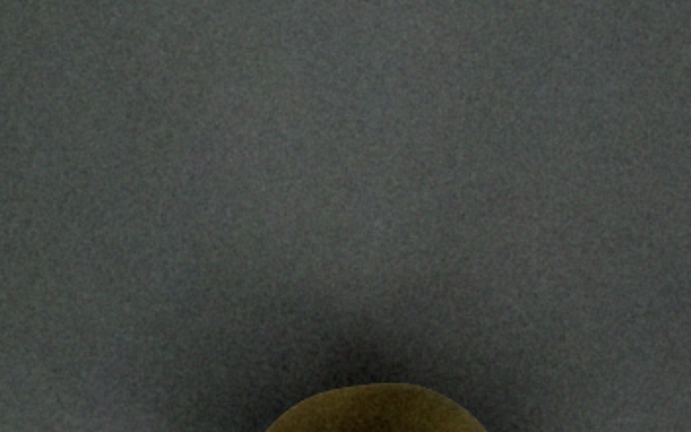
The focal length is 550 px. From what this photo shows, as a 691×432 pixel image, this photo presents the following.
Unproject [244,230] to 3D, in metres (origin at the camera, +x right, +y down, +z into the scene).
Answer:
(-0.034, 0.005, 0.184)

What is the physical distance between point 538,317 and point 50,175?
171mm

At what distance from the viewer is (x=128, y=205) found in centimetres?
18.6

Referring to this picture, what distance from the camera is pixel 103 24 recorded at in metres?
0.187

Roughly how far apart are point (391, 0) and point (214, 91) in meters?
0.065

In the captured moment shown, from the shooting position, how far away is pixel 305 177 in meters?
0.183

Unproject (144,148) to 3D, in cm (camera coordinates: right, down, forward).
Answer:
(-6.7, -2.2, 18.6)

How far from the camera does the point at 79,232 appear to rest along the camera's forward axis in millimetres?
187

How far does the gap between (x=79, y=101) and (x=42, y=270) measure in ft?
0.193

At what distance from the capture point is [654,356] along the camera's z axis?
6.96 inches

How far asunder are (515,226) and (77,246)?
147 millimetres

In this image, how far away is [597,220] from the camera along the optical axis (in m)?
0.178

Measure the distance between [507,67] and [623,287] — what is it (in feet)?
0.265

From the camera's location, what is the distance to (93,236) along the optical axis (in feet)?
0.611

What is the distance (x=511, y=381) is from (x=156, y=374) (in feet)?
0.394

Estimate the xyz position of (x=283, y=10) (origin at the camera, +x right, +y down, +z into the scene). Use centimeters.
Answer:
(-2.0, -6.7, 18.4)

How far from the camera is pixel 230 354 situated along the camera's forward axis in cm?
18.3

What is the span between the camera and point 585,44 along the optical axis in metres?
0.180
